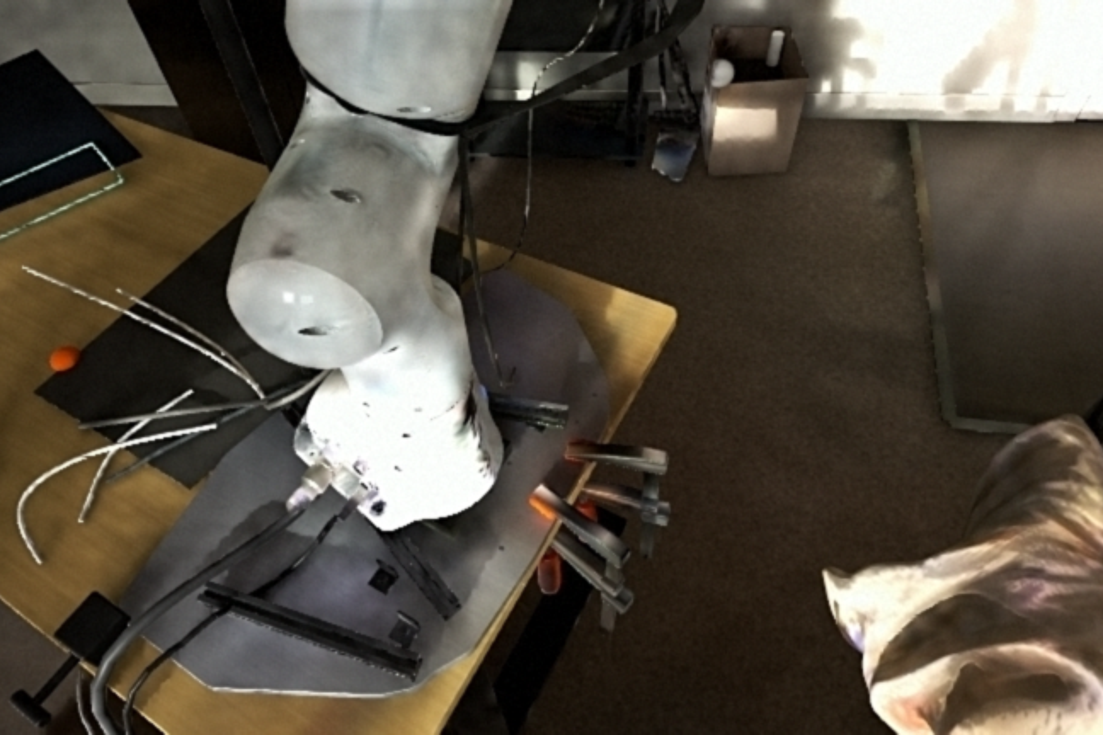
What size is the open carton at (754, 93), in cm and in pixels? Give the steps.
Physical size: about 42.6 cm
Opposite edges: (754, 25), (754, 173)
Size in pixels = 173 - 25 = 148 px
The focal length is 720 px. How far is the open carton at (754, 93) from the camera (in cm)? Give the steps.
Distance from the camera = focal length * physical size / size in pixels = 720 * 42.6 / 148 = 207.2 cm
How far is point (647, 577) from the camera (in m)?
1.448
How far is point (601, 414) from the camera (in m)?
0.797
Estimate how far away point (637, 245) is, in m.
2.041
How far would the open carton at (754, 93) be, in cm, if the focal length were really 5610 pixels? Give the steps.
Distance from the camera = focal length * physical size / size in pixels = 5610 * 42.6 / 148 = 1614.8 cm
